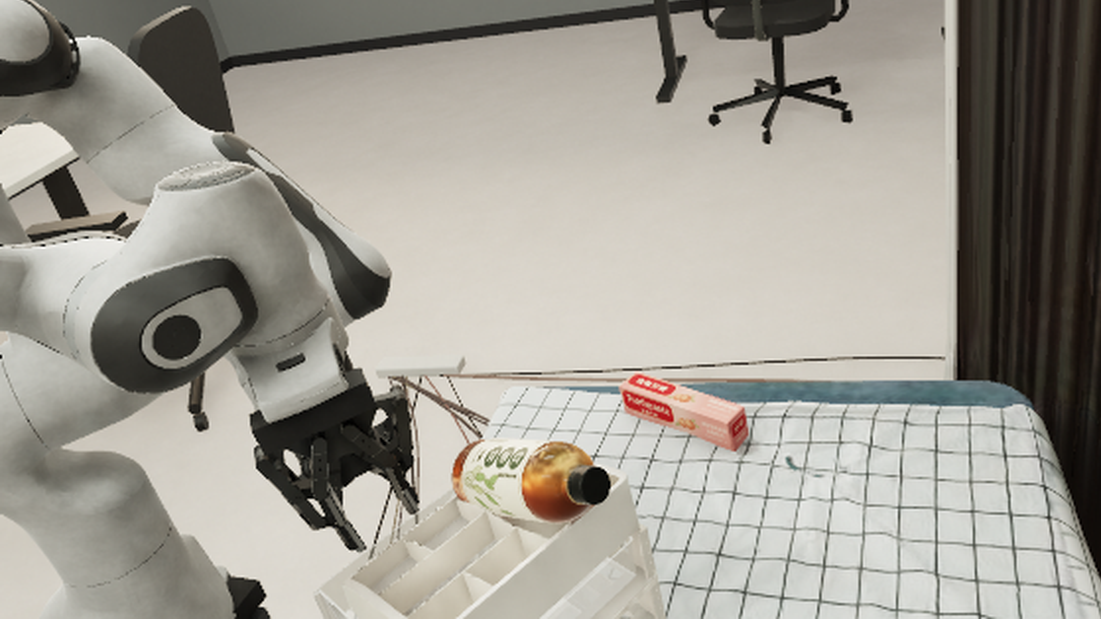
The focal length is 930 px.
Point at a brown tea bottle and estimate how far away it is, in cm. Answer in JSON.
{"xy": [485, 478], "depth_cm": 80.4}
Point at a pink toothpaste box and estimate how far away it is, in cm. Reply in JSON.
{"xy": [692, 412], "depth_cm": 118.8}
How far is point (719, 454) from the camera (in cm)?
116.9
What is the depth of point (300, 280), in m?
0.72
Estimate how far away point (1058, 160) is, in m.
1.19
